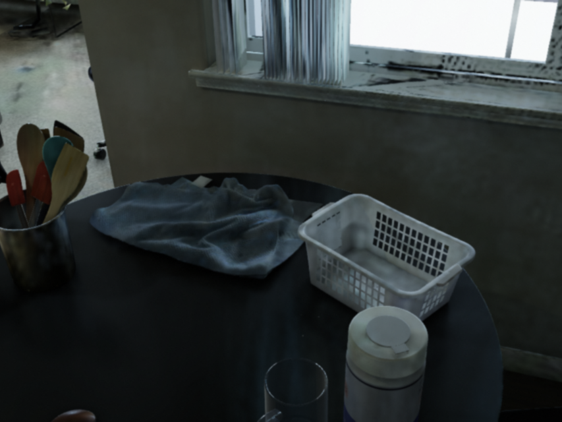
Query: Of the flat wooden spatula at (72, 159) and pixel (370, 353), which one is farther from the camera? Answer in a sentence.
Result: The flat wooden spatula at (72, 159), it's more distant.
Query: How much further from the camera does the red scraper at (17, 194) appear to be than the white canister at (390, 396), in centimeters? Tell me briefly.
Result: Around 39 cm, I think.
Query: Depth to the white plastic basket at (408, 287), please. Give it in centimeters. Tell me briefly.
Result: Depth: 130 cm.
Query: Quick one: depth of the silver utensil holder at (47, 246), in centimeters? Tell me briefly.
Result: About 126 cm from the camera.
Query: ok so pixel (360, 192) and the blue-gray cloth at (256, 221), which one is further away from the camera in this shot
Answer in a sentence.
Result: Pixel (360, 192) sits farther back.
Query: please estimate depth for pixel (364, 390)
Give it in centimeters. Answer in a sentence.
Result: I'd say 92 cm.
Query: Which of pixel (400, 271) or pixel (267, 152) is the shorter distance from the camera? Tell me briefly.
Result: pixel (400, 271)
Query: How far does pixel (292, 334) lie from the point of view of this shot, in centimeters? Answer in a sentence.
Result: Pixel (292, 334) sits about 121 cm away.
